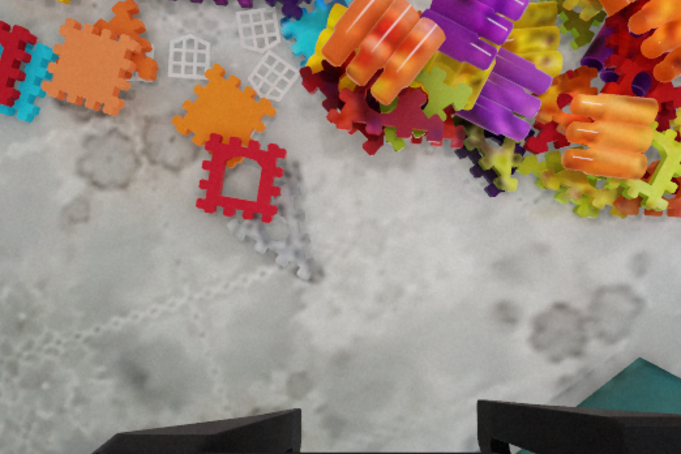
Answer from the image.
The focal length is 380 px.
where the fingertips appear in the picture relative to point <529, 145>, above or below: below
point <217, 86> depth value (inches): 9
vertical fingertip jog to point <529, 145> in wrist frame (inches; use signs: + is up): 5
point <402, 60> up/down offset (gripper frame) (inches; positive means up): 6
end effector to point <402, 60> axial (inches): 1
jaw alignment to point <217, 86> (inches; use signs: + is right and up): -4, 6
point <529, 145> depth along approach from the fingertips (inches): 3
